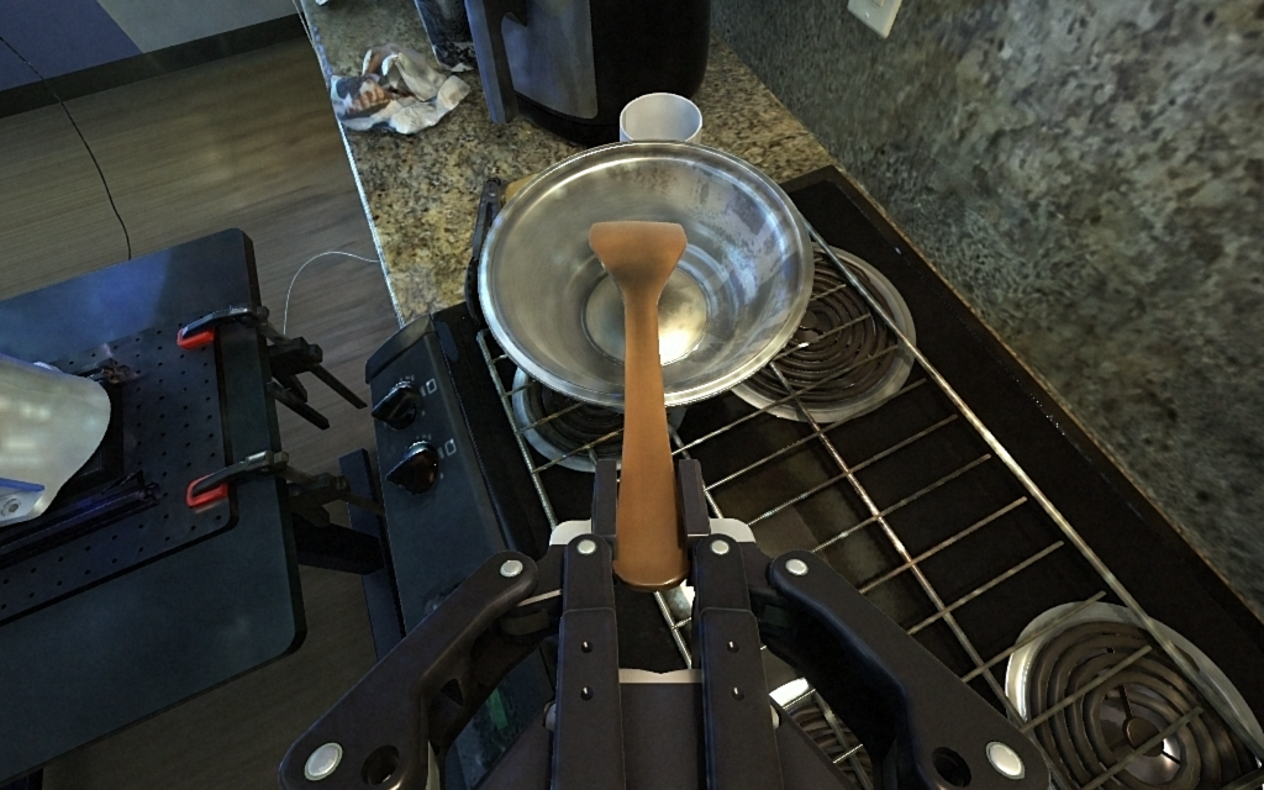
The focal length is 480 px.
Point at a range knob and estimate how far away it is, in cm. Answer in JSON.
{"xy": [414, 469], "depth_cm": 47.6}
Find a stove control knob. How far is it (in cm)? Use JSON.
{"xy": [407, 407], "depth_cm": 51.1}
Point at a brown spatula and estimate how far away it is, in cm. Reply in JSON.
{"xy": [644, 540], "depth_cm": 14.2}
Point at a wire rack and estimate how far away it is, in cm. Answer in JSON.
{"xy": [960, 637], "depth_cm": 38.1}
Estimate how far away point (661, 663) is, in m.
0.395
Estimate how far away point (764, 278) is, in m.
0.374
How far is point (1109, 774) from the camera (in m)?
0.340
